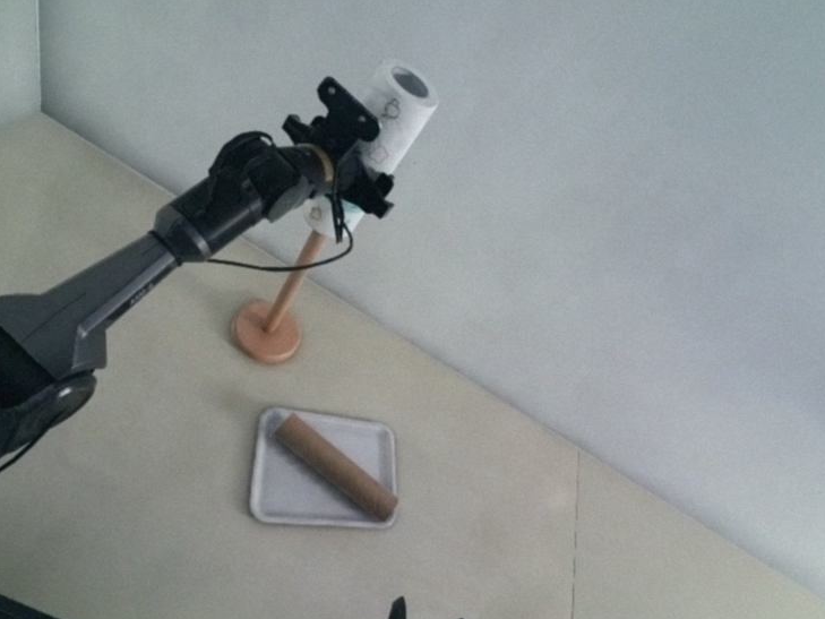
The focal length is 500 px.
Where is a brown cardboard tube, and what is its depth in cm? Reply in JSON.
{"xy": [369, 487], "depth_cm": 87.0}
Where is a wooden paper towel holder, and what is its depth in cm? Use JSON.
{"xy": [258, 328], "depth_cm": 96.1}
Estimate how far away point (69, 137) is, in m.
1.002
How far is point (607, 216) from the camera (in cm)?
83.5
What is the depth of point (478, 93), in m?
0.757
